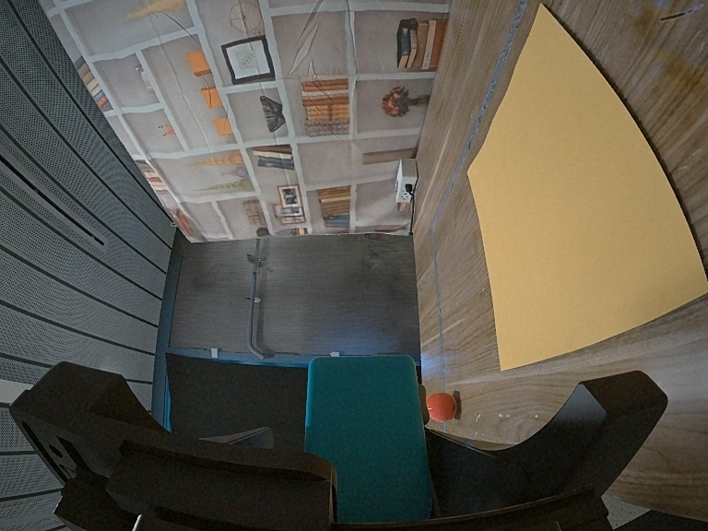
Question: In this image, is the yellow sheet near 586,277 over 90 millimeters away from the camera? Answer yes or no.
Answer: Yes

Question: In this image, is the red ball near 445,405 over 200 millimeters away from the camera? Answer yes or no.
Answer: Yes

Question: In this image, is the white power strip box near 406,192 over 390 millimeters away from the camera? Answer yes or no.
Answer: Yes

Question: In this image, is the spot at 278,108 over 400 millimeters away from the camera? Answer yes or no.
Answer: Yes

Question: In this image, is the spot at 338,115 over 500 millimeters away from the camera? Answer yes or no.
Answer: Yes

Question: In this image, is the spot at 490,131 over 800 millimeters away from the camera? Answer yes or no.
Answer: No

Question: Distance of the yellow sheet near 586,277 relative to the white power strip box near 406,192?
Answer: Approximately 775 millimeters

